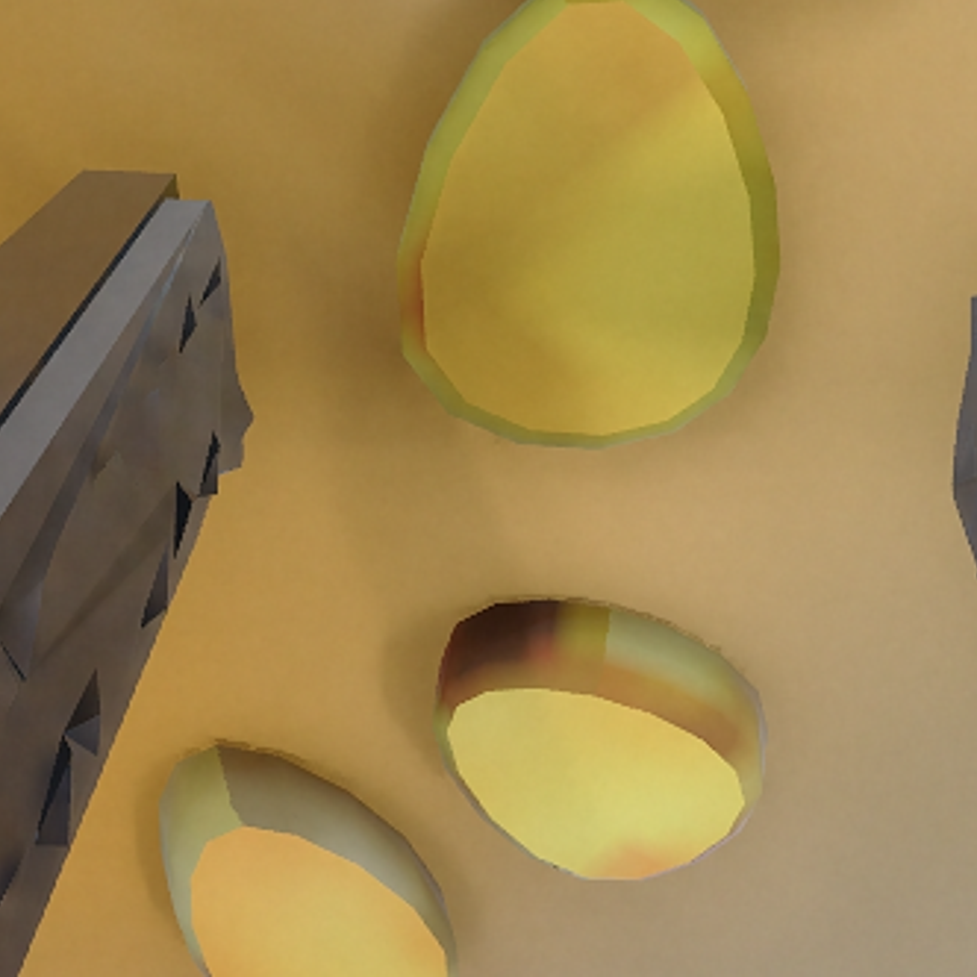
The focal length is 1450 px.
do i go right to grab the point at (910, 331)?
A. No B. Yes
B
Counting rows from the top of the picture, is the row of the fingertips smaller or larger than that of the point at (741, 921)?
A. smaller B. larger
A
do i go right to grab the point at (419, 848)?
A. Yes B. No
B
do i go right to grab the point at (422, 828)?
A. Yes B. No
B
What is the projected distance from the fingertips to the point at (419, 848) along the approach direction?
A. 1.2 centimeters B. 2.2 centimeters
B
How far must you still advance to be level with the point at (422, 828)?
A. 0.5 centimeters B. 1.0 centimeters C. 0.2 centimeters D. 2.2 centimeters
D
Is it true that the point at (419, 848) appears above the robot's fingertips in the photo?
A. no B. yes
A
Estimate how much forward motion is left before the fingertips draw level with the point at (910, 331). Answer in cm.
2.2 centimeters
